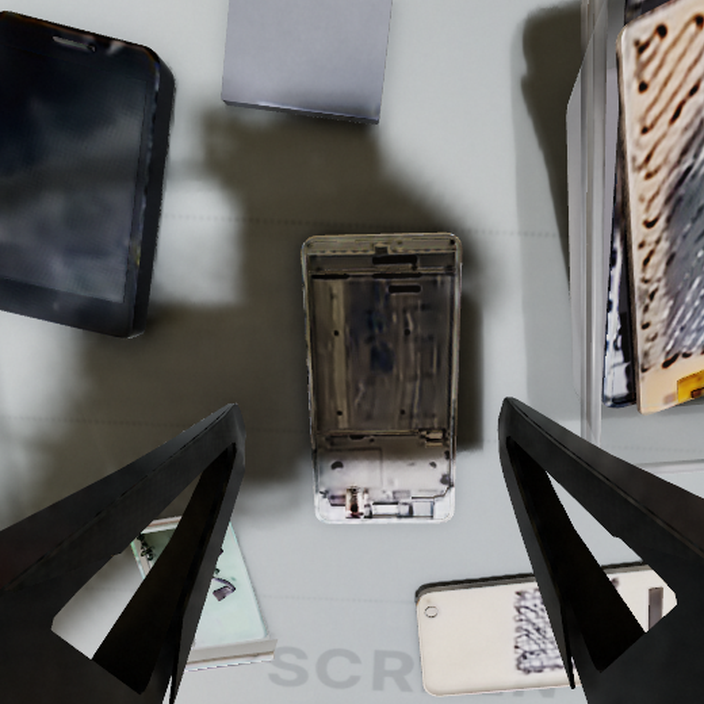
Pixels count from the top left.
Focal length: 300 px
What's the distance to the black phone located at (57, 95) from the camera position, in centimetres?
11.0 centimetres.
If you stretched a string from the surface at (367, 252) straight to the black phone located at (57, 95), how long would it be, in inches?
4.8 inches.
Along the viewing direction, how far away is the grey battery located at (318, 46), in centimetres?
10.3 centimetres.
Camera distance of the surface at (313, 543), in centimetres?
16.7 centimetres.
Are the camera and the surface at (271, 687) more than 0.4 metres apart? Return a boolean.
False
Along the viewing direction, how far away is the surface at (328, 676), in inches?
7.5 inches.
